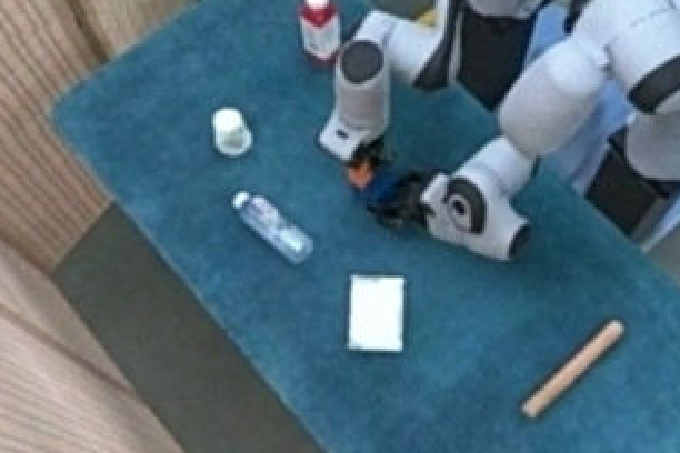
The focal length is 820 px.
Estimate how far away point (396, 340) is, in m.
1.533
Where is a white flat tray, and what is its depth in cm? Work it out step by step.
Location: (376, 318)
Edges: (374, 350), (378, 277)
Apparent size = sqrt((378 - 374)^2 + (350 - 277)^2) = 73 px
Actual size ≈ 14.3 cm
Distance = focal length * actual size / apparent size = 820 * 14.3 / 73 = 160.6 cm
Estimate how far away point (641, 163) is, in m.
1.601
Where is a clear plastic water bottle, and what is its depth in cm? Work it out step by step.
Location: (270, 218)
Edges: (242, 200), (306, 255)
Apparent size = sqrt((306 - 242)^2 + (255 - 200)^2) = 84 px
Actual size ≈ 16.6 cm
Distance = focal length * actual size / apparent size = 820 * 16.6 / 84 = 162.0 cm
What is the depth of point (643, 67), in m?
1.044
